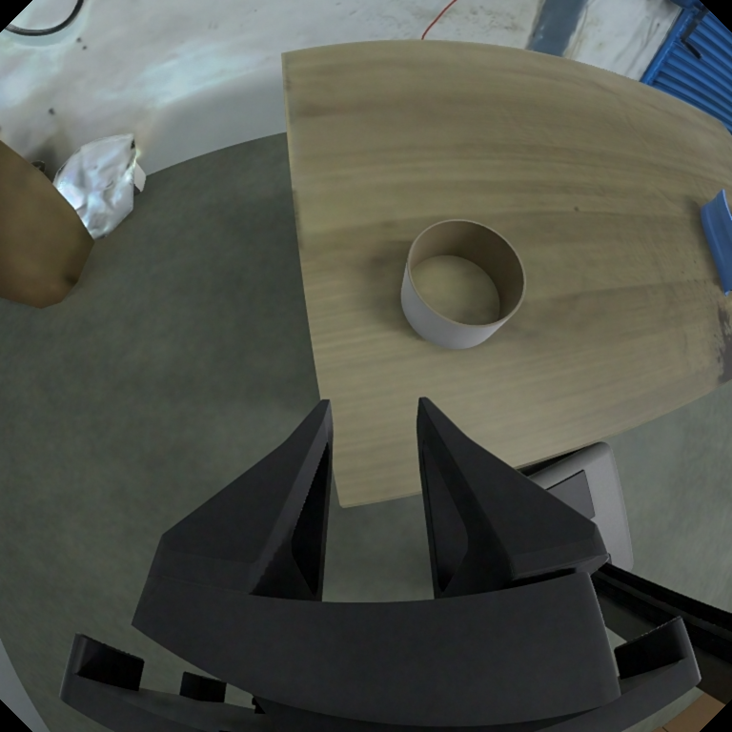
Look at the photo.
**Question:** Camera-to-point (x=416, y=316) range? Reply in plain English.
**Answer:** The distance from the camera to point (x=416, y=316) comes out to 224 mm.

**Question:** Can you measure point (x=457, y=588) to point (x=416, y=316)? Reply in plain English.
**Answer:** Point (x=416, y=316) lies at a distance from point (x=457, y=588) of about 180 mm.

**Question:** Is point (x=457, y=588) more in the foreground than point (x=432, y=634)? Reply YES or NO.
**Answer:** NO

